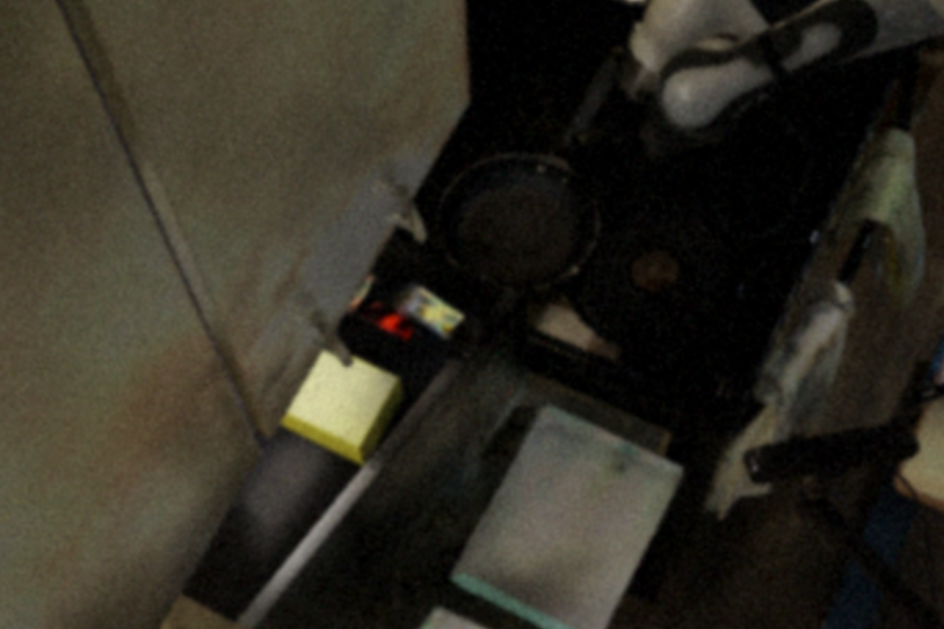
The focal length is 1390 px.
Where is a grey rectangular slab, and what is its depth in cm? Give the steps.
Position in the image: (581, 569)
Edge pixels: (520, 617), (613, 436)
Span in the image = √((613 − 520)² + (617 − 436)²) = 203 px
Physical span ≈ 27.2 cm
Distance = focal length × physical span ÷ span in the image = 1390 × 27.2 ÷ 203 = 186.2 cm
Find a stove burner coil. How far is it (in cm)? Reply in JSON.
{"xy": [652, 260], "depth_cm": 185.1}
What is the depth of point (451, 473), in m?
1.757
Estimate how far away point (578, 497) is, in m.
1.790
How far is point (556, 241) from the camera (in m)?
1.867
